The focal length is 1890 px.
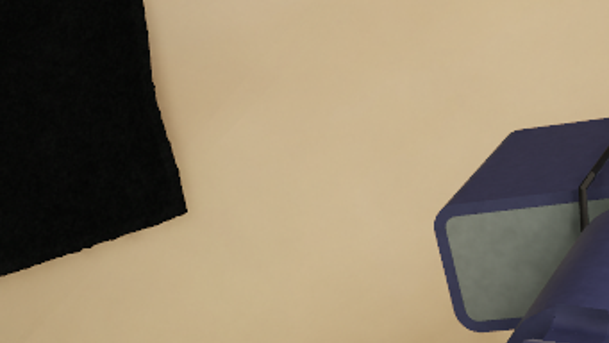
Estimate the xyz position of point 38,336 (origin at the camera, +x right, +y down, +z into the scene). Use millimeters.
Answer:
(-148, 92, 1060)

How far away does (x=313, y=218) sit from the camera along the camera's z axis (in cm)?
102.6

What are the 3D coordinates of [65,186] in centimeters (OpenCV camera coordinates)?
(-13.5, 0.9, 107.3)

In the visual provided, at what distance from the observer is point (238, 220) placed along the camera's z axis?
1039 mm

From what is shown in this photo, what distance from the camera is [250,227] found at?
103.6 centimetres

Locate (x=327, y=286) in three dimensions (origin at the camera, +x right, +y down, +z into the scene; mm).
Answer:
(12, 62, 1015)

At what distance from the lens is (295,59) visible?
105.0cm

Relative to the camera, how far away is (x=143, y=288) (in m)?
1.047

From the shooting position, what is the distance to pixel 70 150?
3.533 feet

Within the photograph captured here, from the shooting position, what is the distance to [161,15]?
108.2 centimetres

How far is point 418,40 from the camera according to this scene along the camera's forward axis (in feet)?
3.380

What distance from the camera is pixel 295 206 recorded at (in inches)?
40.58
